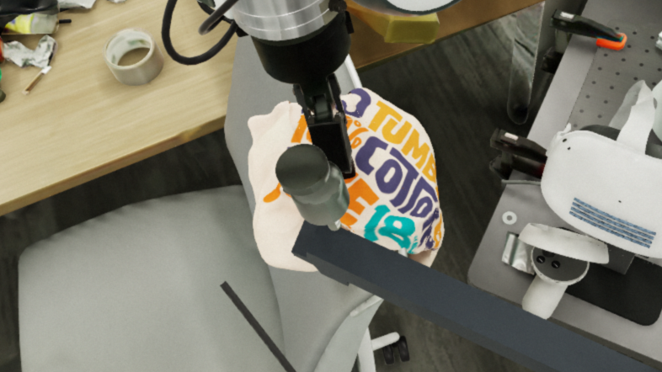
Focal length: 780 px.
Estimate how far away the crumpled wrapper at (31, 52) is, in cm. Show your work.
Actual size ≈ 9.3 cm
Opposite edges: (4, 54), (57, 51)
Apparent size = sqrt((57 - 4)^2 + (54 - 51)^2) = 53 px
Depth = focal length * actual size / apparent size = 780 * 9.3 / 53 = 136.9 cm
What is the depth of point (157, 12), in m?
1.351
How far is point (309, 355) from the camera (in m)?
0.830
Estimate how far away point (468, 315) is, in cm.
49.1
